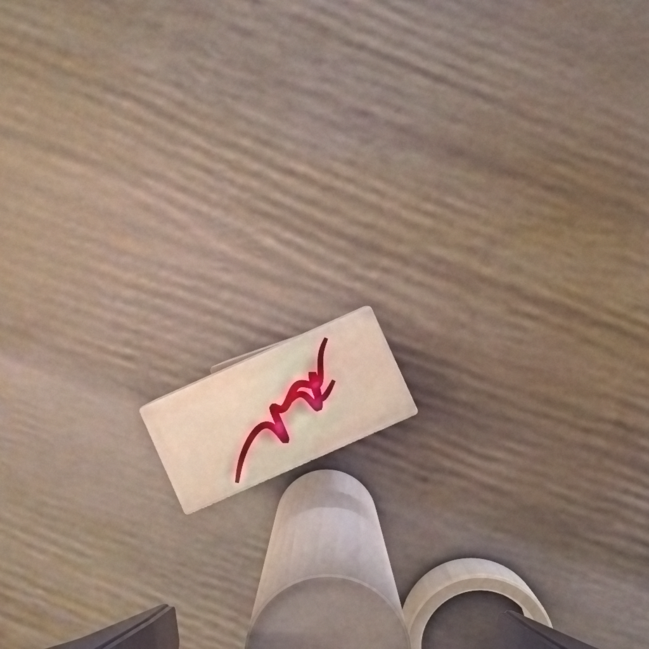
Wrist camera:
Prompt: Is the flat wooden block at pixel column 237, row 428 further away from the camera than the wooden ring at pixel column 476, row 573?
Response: No.

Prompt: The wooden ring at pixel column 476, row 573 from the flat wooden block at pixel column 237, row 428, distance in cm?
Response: 8 centimetres.

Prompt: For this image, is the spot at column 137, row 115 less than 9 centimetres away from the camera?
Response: No.

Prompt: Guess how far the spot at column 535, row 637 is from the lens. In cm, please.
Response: 12 centimetres.

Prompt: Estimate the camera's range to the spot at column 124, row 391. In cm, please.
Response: 23 centimetres.

